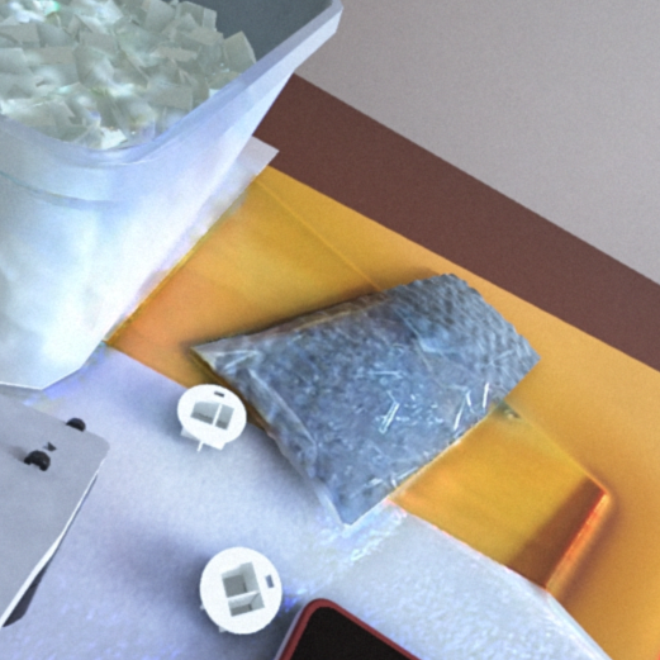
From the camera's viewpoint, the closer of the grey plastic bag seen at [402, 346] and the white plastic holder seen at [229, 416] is the white plastic holder.
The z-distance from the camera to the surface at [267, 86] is 27.2cm.
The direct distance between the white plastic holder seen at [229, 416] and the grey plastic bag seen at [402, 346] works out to 11.5cm.
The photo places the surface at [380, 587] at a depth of 26.9cm.
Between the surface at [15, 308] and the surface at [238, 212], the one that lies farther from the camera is the surface at [238, 212].
